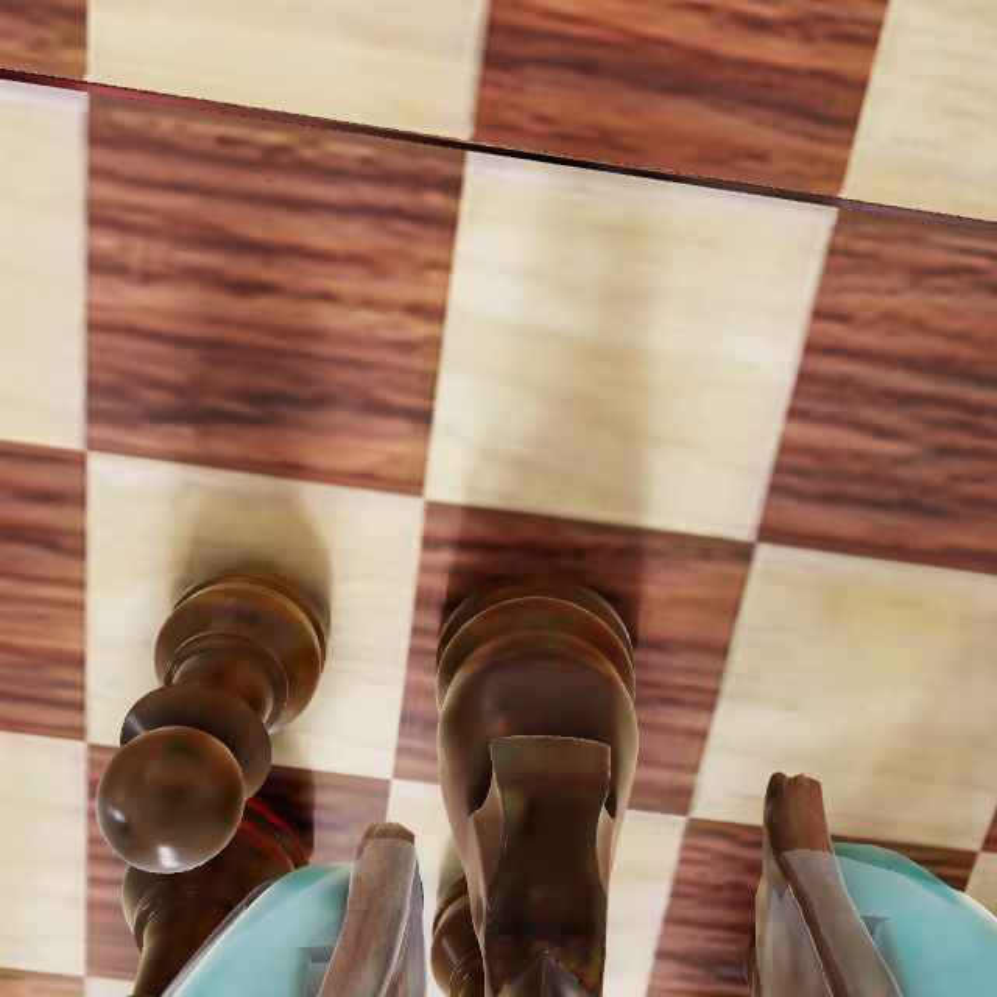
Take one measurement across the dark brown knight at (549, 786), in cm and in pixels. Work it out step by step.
Actual span ≈ 1.5 cm
Opposite edges: (441, 790), (632, 783)
Span in pixels = √((632 − 441)² + (790 − 783)²) = 191 px
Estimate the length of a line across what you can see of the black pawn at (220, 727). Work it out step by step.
Actual span ≈ 1.0 cm
Opposite edges: (149, 692), (272, 753)
Span in pixels = √((272 − 149)² + (753 − 692)²) = 137 px
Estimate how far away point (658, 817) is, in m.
0.105
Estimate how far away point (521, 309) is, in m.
0.087
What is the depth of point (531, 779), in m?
0.067
